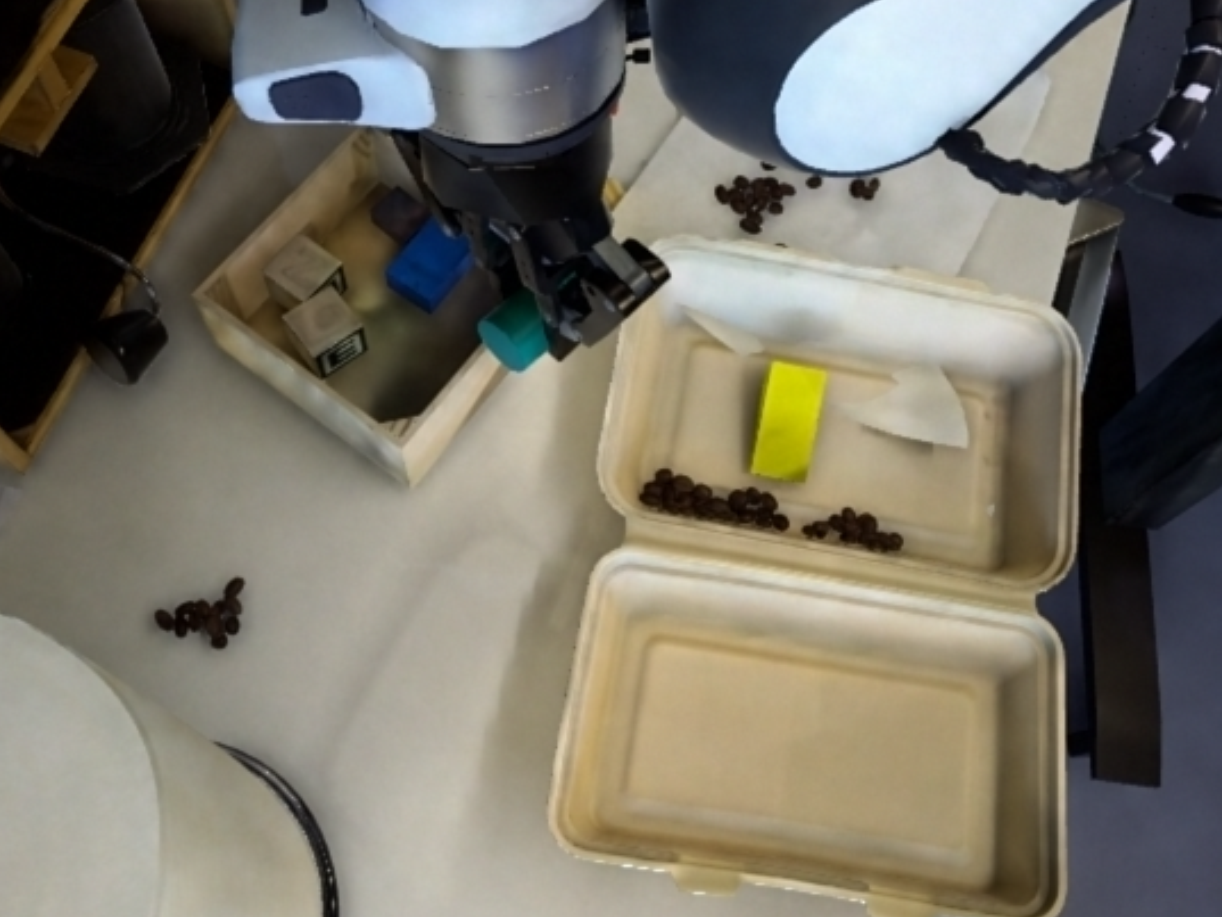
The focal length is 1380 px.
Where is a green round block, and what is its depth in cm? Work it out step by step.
Position in the image: (519, 340)
Opposite edges: (498, 305), (540, 357)
Apparent size = sqrt((540 - 498)^2 + (357 - 305)^2) = 67 px
True size ≈ 2.9 cm
Distance = focal length * true size / apparent size = 1380 * 2.9 / 67 = 59.7 cm
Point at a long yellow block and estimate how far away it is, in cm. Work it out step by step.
Position in the image: (777, 453)
Opposite edges: (776, 477), (798, 364)
Apparent size = sqrt((798 - 776)^2 + (477 - 364)^2) = 115 px
True size ≈ 5.9 cm
Distance = focal length * true size / apparent size = 1380 * 5.9 / 115 = 70.8 cm
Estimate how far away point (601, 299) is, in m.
0.521
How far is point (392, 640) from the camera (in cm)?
66.2
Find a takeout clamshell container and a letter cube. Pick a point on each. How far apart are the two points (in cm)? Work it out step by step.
Takeout clamshell container: at (786, 704), depth ≈ 64.6 cm
Letter cube: at (317, 328), depth ≈ 69.1 cm
Offset in the image plane ≈ 29.0 cm
Depth offset = 69.1 - 64.6 = 4.5 cm
Straight-line distance = sqrt(offset in the image plane^2 + depth offset^2) = sqrt(29.0^2 + 4.5^2) = 29.3 cm
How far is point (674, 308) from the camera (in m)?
0.742
